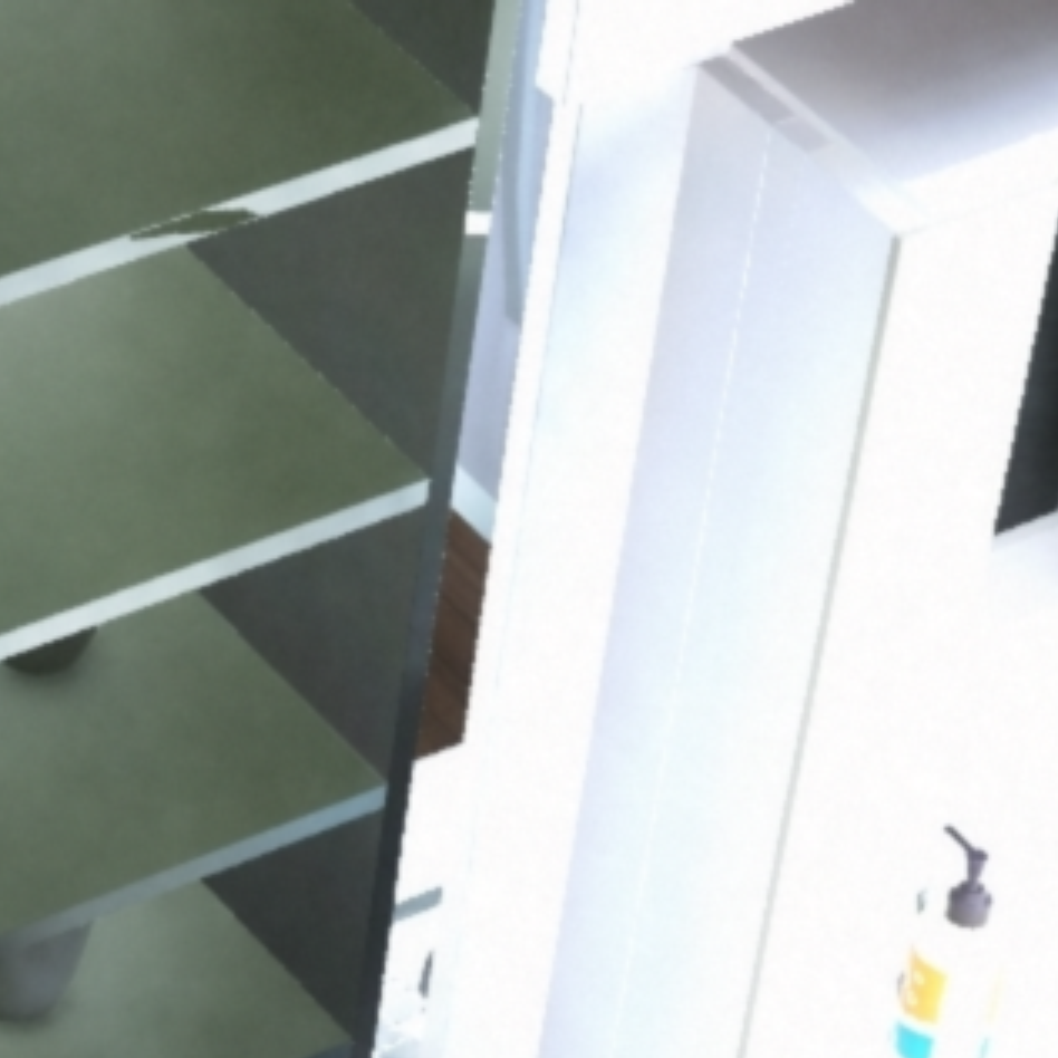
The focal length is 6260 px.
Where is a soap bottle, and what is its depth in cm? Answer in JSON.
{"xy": [962, 1019], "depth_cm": 403.1}
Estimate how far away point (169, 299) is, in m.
3.532
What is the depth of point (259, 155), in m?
3.226
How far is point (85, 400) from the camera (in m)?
3.460
